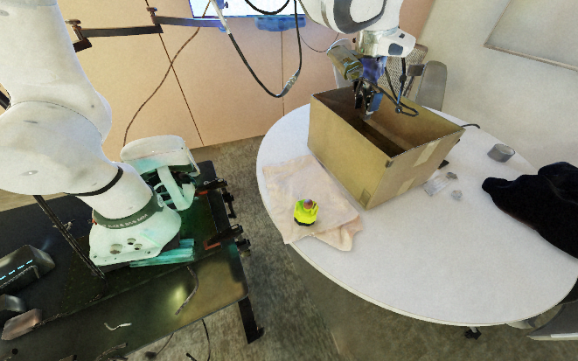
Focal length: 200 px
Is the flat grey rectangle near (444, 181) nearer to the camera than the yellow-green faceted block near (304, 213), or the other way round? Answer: The yellow-green faceted block
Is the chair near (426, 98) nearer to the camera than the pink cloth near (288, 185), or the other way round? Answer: The pink cloth
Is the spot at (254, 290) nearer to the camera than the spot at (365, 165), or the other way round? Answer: The spot at (365, 165)
